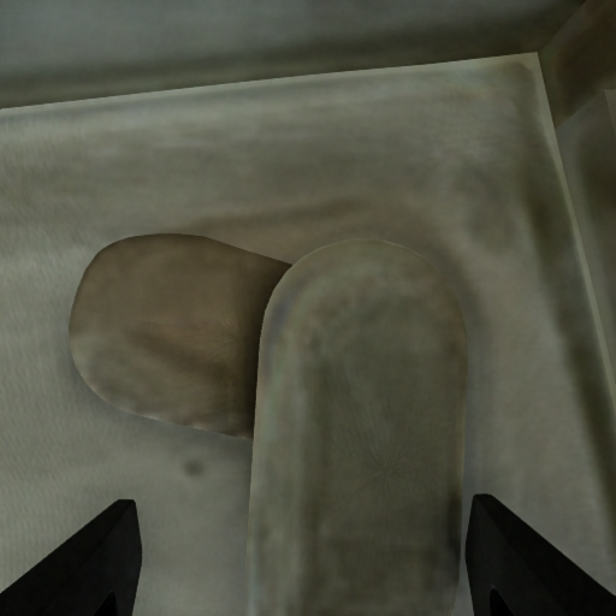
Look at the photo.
which is deeper the point at (x=229, y=410) or the point at (x=544, y=610) Answer: point at (x=229, y=410)
Quick one: the point at (x=241, y=252) or the point at (x=122, y=5), which is farther out from the camera? Answer: point at (x=241, y=252)
Is the separation between the point at (x=240, y=368) and the camera under 0.08 m? Answer: Nope
How far from the camera would you say the point at (x=134, y=552) is in m? Digits only. Answer: 0.108
what's the real distance the point at (x=544, y=610) to the point at (x=241, y=252)
In m, please. Digits only. Answer: 0.076
please estimate depth for the point at (x=176, y=10)
In m, please. Digits only. Answer: 0.088
